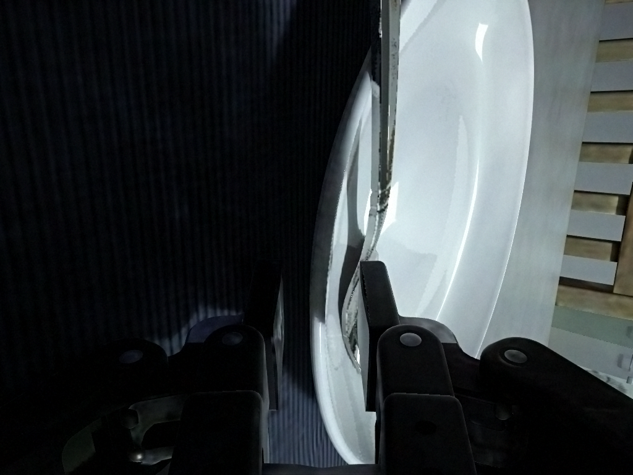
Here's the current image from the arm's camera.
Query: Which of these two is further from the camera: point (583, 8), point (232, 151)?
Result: point (583, 8)
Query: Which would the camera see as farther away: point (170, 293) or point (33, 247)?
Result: point (170, 293)
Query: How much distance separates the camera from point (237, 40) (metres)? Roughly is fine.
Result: 0.13
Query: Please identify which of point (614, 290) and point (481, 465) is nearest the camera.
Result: point (481, 465)
